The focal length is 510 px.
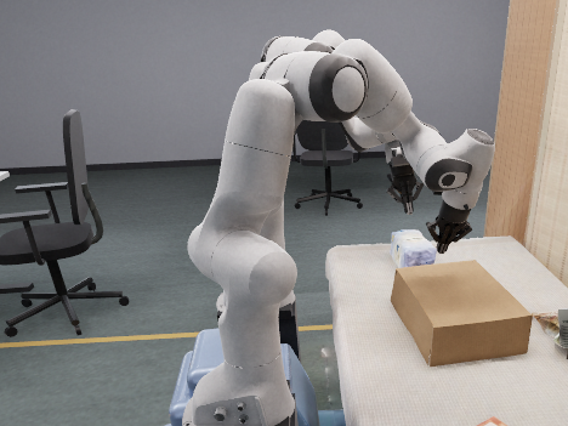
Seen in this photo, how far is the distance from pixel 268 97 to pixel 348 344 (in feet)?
2.23

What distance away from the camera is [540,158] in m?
1.69

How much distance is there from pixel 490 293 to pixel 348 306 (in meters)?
0.41

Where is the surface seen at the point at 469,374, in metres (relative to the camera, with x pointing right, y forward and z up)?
(0.429, 1.082, -0.373)

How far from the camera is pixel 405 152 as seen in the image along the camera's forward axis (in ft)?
3.98

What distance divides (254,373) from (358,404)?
256 mm

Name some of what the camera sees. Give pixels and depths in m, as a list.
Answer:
- brown cardboard box (463, 322): 1.113 m

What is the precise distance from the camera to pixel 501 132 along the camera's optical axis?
6.826 ft

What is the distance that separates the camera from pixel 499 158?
2.10 meters

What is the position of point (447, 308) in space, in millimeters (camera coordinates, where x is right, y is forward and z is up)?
(402, 1181, -235)

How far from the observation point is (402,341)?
1245 mm

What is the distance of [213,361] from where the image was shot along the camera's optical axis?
119.6 centimetres

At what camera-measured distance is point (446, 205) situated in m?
1.24

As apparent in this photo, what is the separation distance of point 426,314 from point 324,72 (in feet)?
2.04

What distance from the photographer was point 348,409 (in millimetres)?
1073
